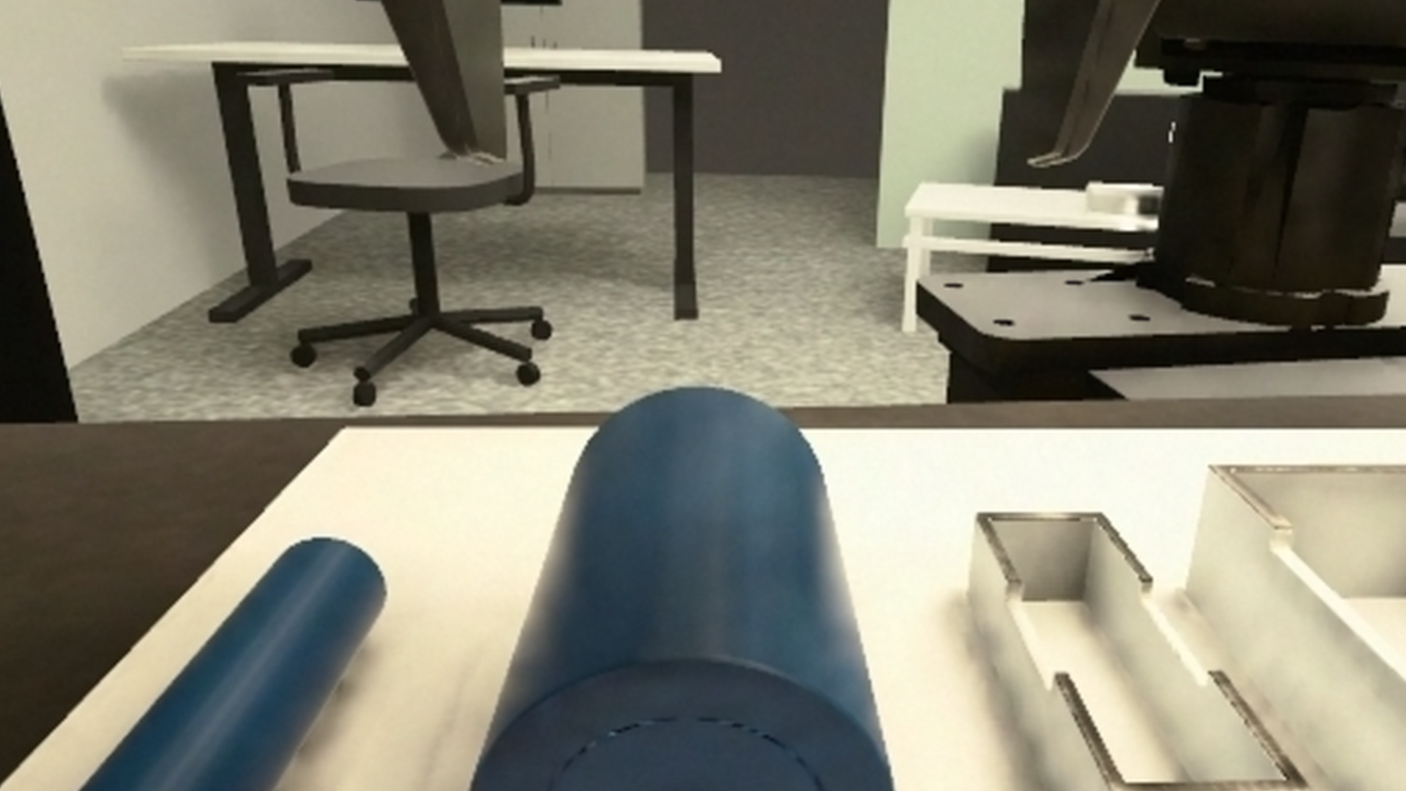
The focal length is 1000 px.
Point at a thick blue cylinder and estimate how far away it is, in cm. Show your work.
Position in the image: (630, 761)
Opposite edges: (518, 639), (890, 761)
Apparent span = √((890 − 518)² + (761 − 639)²) = 391 px
True span ≈ 3.2 cm
Distance from the camera = focal length × true span ÷ apparent span = 1000 × 3.2 ÷ 391 = 8.2 cm
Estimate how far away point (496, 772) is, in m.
0.074
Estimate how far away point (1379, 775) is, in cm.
10.2
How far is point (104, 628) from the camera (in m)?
0.141
